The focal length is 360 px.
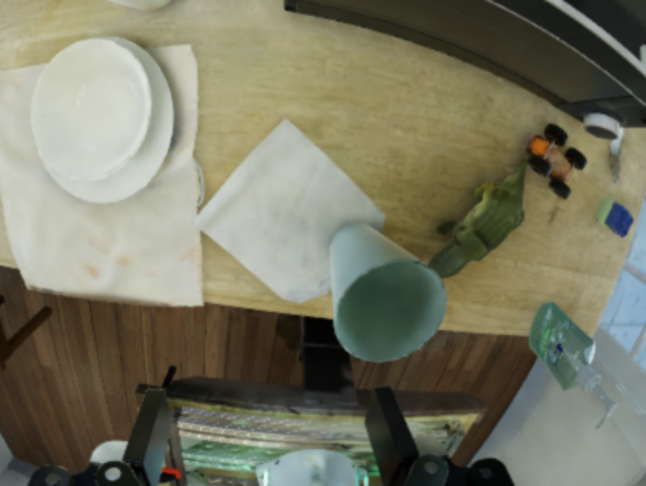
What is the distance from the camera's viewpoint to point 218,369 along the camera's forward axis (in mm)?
1518

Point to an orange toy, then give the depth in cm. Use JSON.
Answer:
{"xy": [555, 168], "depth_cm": 32.7}

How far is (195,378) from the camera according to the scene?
53.9 centimetres

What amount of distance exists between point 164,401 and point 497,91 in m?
0.39

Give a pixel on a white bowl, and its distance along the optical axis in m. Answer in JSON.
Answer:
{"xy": [96, 87], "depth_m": 0.283}

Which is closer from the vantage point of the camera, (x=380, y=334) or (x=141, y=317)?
(x=380, y=334)

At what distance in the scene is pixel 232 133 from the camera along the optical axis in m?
0.33

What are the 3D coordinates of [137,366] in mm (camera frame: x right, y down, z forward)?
(-883, 606, 1491)

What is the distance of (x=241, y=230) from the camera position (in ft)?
1.18

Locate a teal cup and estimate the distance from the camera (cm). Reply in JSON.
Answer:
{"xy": [366, 309], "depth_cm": 32.7}

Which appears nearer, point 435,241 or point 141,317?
point 435,241

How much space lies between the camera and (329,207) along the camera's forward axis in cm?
35.6

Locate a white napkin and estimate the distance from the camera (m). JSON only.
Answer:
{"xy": [299, 192], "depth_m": 0.348}

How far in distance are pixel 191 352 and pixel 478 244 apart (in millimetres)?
1453

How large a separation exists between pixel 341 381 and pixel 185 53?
543 mm

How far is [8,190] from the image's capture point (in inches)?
12.23

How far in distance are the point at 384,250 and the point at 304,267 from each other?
134 mm

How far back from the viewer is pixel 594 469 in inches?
40.98

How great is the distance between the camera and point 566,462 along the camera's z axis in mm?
1220

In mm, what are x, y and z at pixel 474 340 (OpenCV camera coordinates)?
(736, 446, 1568)

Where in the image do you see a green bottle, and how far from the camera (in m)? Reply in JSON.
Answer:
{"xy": [563, 354], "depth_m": 0.358}

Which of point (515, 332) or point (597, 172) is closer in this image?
point (597, 172)
